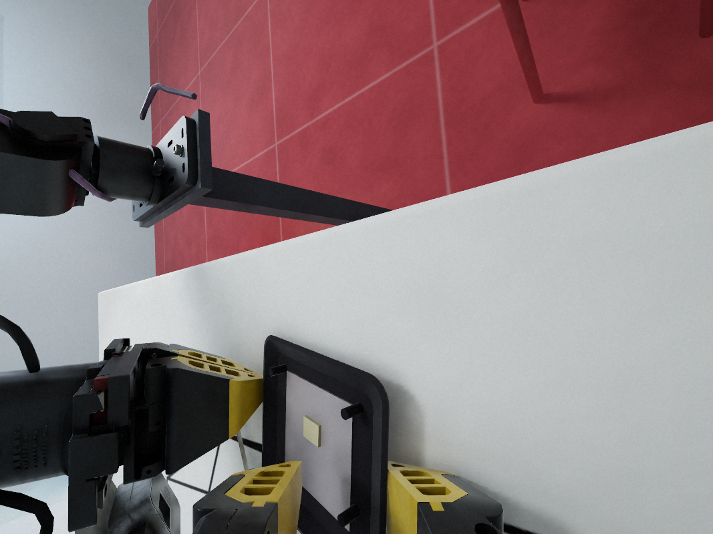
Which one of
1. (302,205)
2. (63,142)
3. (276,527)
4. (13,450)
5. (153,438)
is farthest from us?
(302,205)

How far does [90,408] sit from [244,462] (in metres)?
0.128

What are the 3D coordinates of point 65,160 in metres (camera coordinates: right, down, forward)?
(-0.257, -0.093, 0.249)

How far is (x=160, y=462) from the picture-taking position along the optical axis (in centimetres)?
16.6

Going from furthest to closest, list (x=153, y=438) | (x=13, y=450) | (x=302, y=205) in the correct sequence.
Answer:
(x=302, y=205) > (x=153, y=438) > (x=13, y=450)

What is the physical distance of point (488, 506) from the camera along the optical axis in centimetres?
9.8

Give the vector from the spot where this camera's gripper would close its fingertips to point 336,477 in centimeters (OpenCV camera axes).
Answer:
(-0.3, 0.9, 1.0)

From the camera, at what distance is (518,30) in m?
0.570

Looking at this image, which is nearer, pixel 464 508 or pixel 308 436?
pixel 464 508

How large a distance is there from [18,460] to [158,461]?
6.1cm

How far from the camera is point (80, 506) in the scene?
0.126 m

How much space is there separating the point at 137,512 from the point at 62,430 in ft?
0.236

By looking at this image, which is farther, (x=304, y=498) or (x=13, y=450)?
(x=304, y=498)

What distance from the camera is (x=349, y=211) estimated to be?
0.595 meters

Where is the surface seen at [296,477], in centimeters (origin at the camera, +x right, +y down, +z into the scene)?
(-2.7, 9.1, 13.2)

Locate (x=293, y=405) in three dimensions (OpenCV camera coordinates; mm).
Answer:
(-42, 86, 191)

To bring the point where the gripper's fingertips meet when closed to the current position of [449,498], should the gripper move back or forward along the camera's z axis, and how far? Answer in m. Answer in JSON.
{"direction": "back", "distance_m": 0.050}

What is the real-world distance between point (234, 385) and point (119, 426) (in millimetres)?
59

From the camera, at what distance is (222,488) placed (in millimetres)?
104

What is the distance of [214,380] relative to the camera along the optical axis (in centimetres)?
17.6

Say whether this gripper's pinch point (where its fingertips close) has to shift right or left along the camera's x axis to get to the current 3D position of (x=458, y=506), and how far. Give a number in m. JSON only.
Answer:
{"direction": "right", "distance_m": 0.039}

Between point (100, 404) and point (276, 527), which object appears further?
point (100, 404)

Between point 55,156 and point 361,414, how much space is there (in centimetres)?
32.5

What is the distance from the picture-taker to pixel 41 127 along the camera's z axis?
0.238 meters

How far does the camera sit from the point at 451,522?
91 millimetres

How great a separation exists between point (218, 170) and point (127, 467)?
1.115 ft

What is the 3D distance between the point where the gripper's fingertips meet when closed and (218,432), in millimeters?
78
